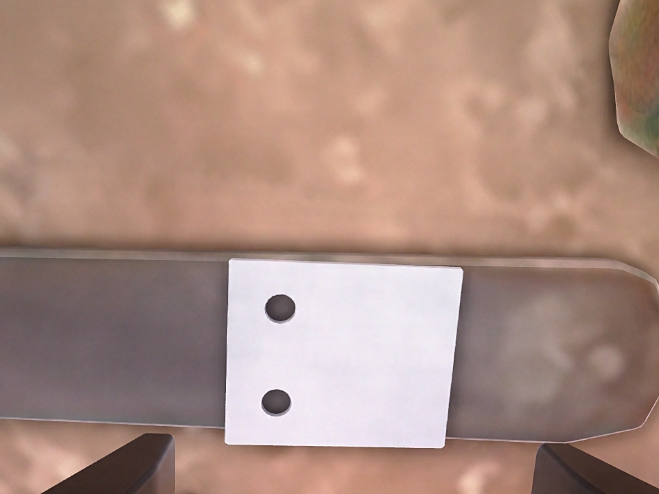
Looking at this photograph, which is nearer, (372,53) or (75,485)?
(75,485)

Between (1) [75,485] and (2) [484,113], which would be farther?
(2) [484,113]

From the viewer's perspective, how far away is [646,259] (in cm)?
15.2

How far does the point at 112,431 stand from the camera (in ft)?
0.508

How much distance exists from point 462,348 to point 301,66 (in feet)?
0.198

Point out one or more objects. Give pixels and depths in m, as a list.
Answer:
- small square plate [362,355]: 0.146 m

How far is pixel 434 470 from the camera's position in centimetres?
16.1

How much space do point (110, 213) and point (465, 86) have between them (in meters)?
0.068

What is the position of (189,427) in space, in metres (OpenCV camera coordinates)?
(-0.027, 0.035, 0.151)

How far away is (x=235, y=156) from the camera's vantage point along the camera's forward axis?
142 mm

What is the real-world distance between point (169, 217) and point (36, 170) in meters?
0.024

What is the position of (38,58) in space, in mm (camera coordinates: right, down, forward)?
(-49, -32, 136)

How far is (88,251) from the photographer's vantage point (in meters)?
0.142

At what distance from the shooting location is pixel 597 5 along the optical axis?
0.139 meters

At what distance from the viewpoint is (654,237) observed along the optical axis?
0.151 m

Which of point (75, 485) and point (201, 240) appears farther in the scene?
point (201, 240)

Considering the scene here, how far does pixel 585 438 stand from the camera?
156mm

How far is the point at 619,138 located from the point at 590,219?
0.016 m
